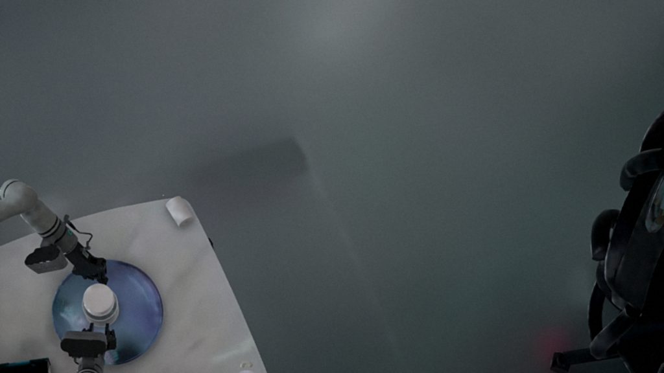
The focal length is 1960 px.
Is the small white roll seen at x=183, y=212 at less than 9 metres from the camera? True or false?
True.
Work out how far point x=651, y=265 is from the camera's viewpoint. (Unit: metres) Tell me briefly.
Along the camera's viewing axis, point x=651, y=265 is 4.59 metres out.
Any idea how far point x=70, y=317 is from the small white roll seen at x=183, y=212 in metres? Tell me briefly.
The 3D distance between point x=70, y=317 and the small white roll seen at x=183, y=212 comes to 0.35 metres.
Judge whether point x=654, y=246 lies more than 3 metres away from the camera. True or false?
True.
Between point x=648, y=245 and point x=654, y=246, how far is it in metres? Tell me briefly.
The estimated distance from point x=648, y=245 to point x=654, y=246 is 0.05 metres.
